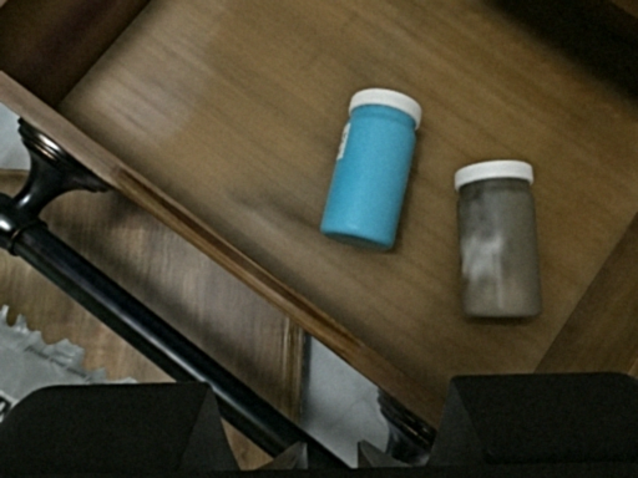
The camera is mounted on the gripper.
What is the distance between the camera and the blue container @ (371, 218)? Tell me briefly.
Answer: That's 25.1 cm.
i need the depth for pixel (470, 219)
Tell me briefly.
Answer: Close to 26.1 cm.
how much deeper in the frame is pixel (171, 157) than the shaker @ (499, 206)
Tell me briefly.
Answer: by 4.4 cm
